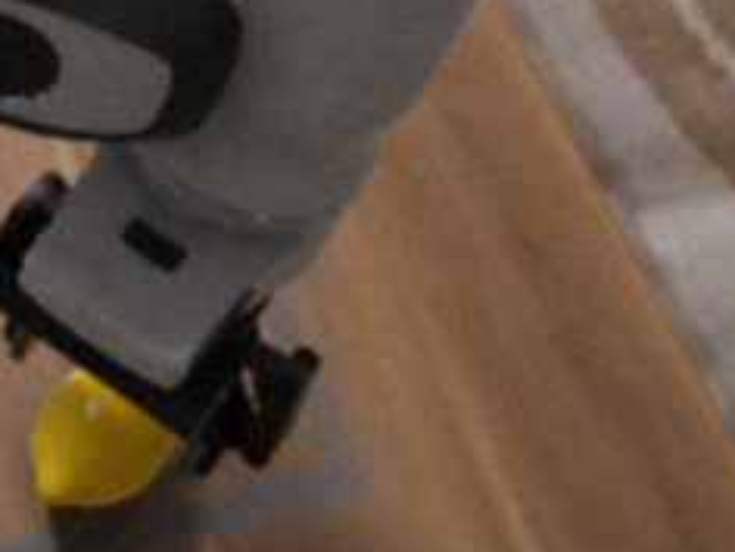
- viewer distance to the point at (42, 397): 694 mm
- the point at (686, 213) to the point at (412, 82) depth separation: 459 mm
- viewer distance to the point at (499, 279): 851 mm
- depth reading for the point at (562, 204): 904 mm
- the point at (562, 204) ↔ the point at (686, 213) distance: 72 mm
